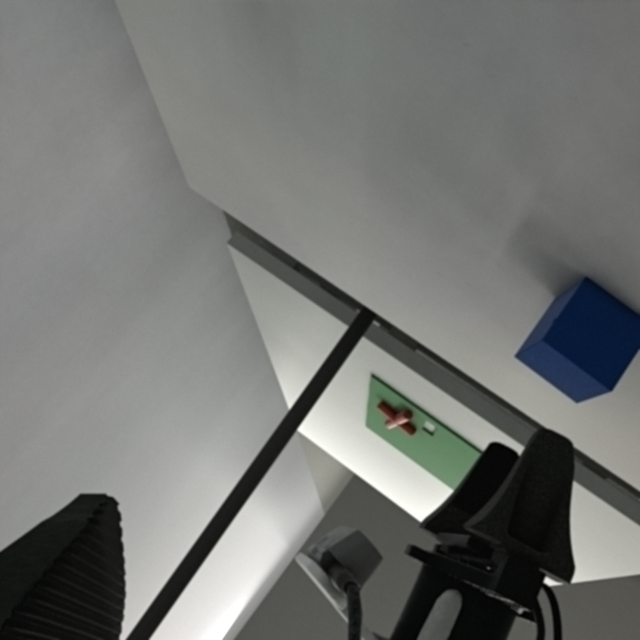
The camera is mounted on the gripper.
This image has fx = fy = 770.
From the camera, how far is the crossed red sticks @ x=404, y=417?
A. 61.3cm
B. 232.8cm
C. 149.2cm
D. 95.6cm
D.
From the camera, how far is the blue cube @ x=589, y=361?
A. 24.0cm
B. 44.0cm
C. 80.8cm
D. 148.1cm
B.
From the camera, how far is the spot at pixel x=245, y=463?
A. 110.3cm
B. 40.5cm
C. 182.1cm
D. 66.9cm
C.
